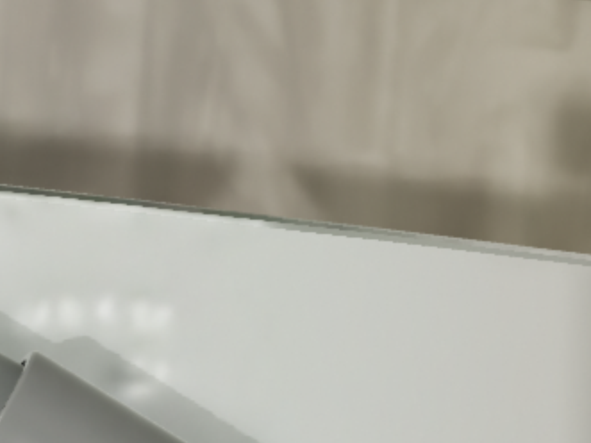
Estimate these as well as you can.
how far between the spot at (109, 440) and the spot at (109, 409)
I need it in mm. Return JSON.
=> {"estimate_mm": 5}
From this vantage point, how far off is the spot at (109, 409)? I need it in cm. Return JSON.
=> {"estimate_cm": 16.6}
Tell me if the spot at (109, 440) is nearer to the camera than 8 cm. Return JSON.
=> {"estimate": false}
